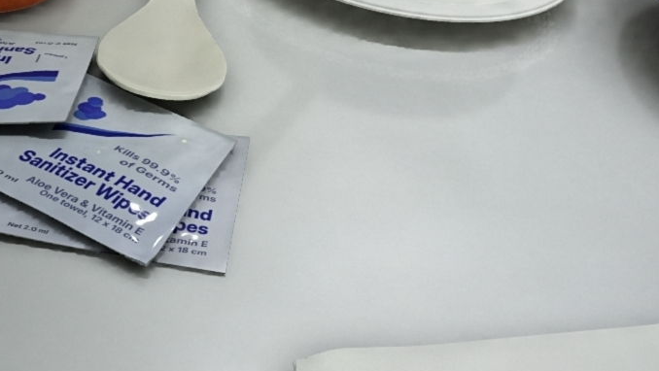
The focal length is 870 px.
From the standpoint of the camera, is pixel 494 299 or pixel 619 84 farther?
pixel 619 84

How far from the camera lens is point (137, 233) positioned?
208mm

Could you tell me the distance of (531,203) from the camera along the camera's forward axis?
9.70 inches

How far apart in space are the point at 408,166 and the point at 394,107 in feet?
0.096

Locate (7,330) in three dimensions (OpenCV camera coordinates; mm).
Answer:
(-67, 30, 187)

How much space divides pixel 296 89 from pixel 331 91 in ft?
0.036

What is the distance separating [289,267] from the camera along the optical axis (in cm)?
21.3

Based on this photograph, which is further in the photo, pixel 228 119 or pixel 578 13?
pixel 578 13

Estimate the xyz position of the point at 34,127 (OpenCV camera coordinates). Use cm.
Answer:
(-7.6, -1.5, 23.2)

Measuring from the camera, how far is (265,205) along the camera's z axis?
229 mm

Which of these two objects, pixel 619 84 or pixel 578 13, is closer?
pixel 619 84

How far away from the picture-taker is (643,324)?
216 mm

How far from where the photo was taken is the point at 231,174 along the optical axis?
235mm

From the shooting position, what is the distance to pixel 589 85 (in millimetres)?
303

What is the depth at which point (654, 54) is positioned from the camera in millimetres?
329

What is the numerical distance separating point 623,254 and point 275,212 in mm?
97

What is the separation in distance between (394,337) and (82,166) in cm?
8.8
